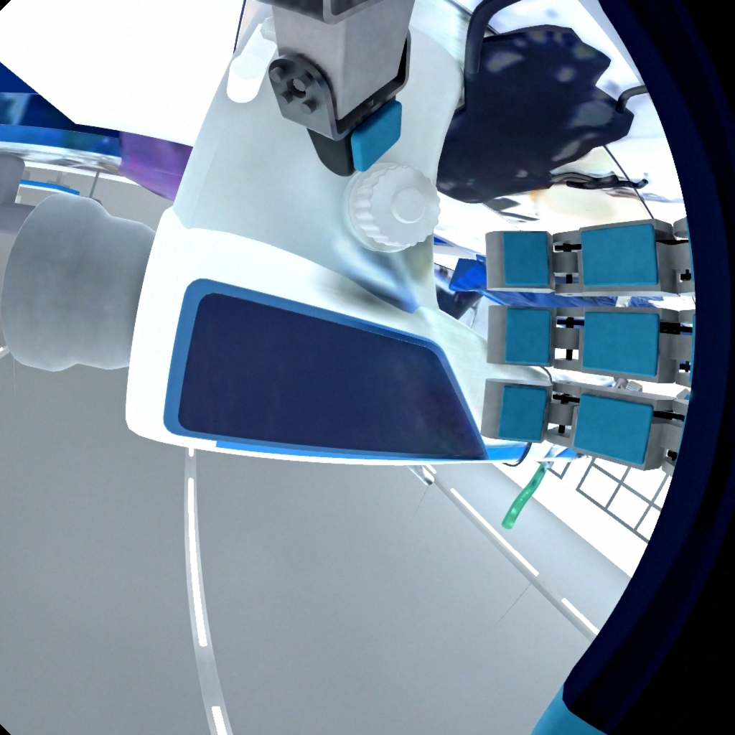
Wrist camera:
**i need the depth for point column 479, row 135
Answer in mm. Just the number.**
172

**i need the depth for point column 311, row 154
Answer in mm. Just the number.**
117

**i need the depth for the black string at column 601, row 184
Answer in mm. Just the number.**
166

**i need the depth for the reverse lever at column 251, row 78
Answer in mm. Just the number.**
81

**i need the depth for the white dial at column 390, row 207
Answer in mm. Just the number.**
119

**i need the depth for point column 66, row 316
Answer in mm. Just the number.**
111

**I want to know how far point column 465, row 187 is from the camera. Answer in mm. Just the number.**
255

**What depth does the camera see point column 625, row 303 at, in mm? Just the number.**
337

